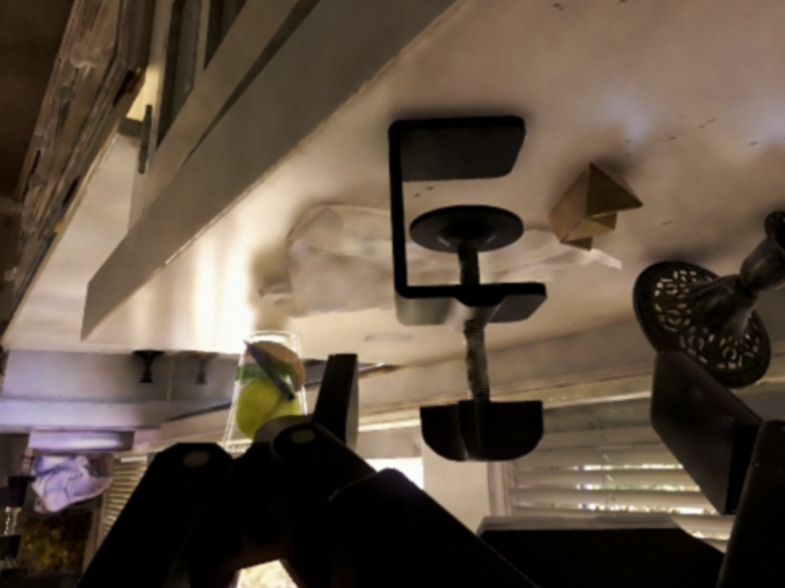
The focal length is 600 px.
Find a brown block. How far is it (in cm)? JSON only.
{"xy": [595, 189], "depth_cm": 27.0}
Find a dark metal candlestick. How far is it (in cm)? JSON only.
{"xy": [737, 301], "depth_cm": 35.4}
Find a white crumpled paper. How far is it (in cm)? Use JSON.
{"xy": [341, 249], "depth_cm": 32.4}
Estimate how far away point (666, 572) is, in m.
0.08
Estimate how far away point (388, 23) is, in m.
0.21
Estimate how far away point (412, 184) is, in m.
0.29
